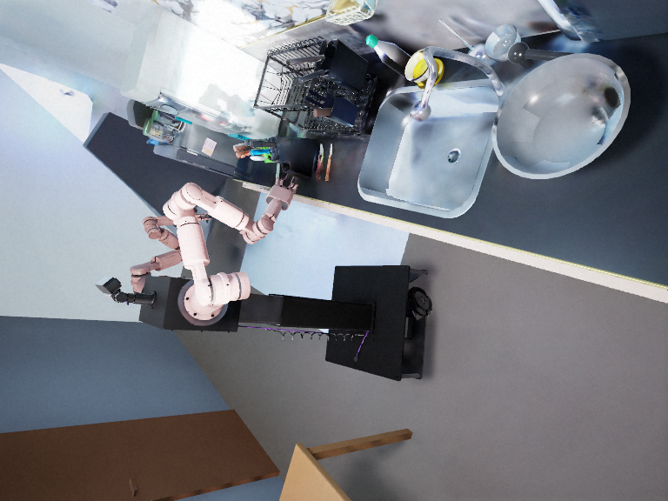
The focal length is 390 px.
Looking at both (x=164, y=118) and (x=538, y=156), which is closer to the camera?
(x=538, y=156)

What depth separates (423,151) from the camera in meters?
1.47

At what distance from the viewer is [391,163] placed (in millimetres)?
1544

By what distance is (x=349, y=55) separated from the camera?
4.255 ft

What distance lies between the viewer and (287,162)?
64.82 inches

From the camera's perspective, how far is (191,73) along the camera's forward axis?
5.582 ft

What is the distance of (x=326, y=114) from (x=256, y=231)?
45.7cm

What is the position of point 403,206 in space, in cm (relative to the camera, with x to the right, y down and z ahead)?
(22.6, -14.4, 129.2)

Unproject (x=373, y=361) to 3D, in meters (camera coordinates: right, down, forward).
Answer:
(0.205, 0.576, 2.048)

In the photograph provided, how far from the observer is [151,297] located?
1431 mm

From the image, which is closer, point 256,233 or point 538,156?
point 538,156

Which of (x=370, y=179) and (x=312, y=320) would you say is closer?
(x=370, y=179)

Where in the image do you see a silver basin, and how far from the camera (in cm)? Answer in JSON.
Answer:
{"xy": [534, 138], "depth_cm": 99.5}

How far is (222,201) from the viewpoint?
1259 millimetres

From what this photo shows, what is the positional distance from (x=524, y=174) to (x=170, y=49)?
1.48 metres

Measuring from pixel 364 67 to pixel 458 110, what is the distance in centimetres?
35.3

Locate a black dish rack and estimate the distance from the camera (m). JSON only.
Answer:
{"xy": [304, 127], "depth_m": 1.769}

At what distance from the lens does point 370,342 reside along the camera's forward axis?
2.09 metres

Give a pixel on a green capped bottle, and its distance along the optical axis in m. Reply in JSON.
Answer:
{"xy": [386, 56], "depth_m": 1.268}

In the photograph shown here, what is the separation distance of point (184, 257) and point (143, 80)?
0.90 m
